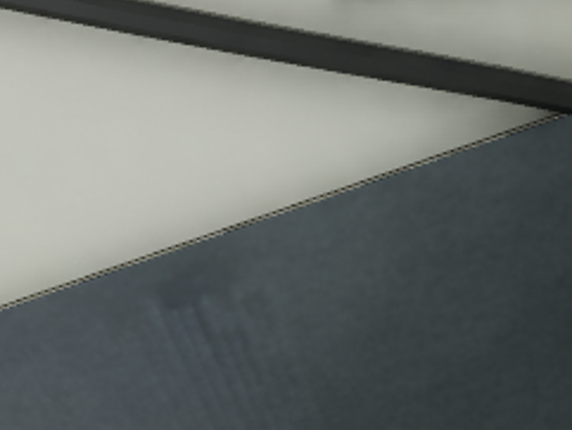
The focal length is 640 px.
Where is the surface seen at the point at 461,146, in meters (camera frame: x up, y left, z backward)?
(0.010, -0.026, -0.093)

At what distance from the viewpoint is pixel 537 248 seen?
0.304 ft

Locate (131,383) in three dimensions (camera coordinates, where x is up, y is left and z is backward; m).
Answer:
(-0.027, 0.024, -0.101)

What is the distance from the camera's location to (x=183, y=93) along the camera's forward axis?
0.092 metres

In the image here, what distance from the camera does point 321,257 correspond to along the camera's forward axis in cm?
9.4

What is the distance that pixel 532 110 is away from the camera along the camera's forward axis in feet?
0.298

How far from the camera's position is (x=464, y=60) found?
0.282 ft

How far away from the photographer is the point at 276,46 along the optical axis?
85 mm

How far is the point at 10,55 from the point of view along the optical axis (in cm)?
9.1

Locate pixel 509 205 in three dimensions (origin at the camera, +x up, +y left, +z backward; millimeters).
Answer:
(1, -32, -91)

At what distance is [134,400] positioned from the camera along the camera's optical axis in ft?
0.334

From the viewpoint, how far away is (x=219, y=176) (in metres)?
0.095
